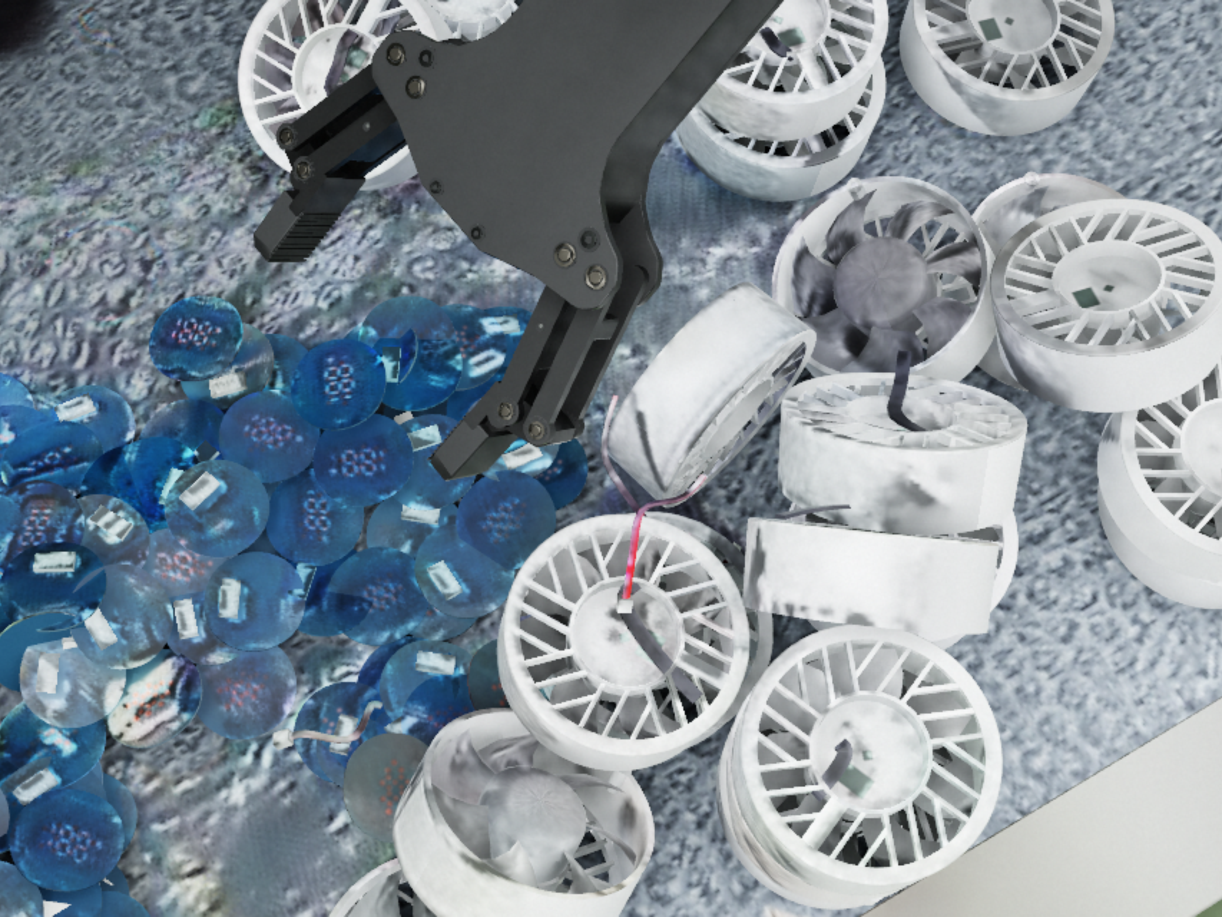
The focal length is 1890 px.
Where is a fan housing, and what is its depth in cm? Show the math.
Location: (876, 426)
Edge pixels: (781, 422), (1021, 462)
Span in pixels = √((1021 - 781)² + (462 - 422)²) = 243 px
True span ≈ 7.3 cm
Depth = focal length × true span / span in pixels = 1890 × 7.3 / 243 = 56.8 cm
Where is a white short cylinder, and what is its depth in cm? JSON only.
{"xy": [1078, 346], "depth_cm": 59.5}
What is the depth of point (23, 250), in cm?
66.8
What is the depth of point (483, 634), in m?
0.628
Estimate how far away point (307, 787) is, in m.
0.607
